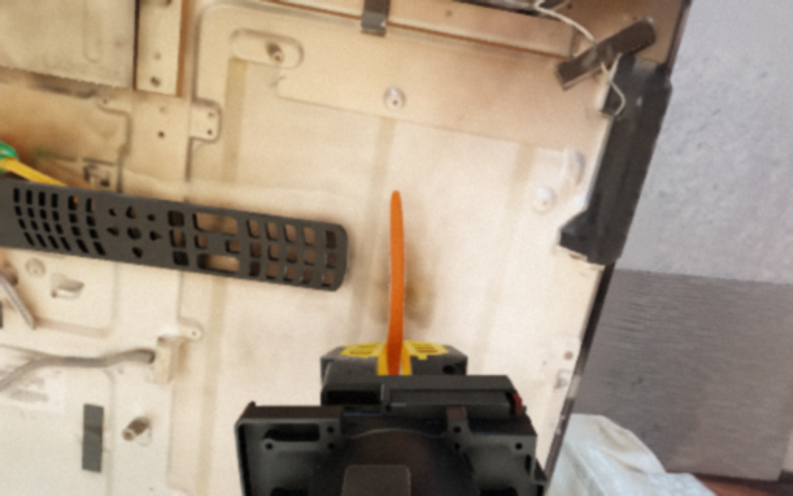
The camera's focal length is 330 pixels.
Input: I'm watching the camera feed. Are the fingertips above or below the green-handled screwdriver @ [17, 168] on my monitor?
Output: In the image, the fingertips are below the green-handled screwdriver @ [17, 168].
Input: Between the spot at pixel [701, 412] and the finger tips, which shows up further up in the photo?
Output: In the photo, the finger tips appear further up.
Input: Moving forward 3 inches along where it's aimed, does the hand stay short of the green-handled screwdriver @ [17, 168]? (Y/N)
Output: N
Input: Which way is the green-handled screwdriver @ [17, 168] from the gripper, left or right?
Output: Should be left.
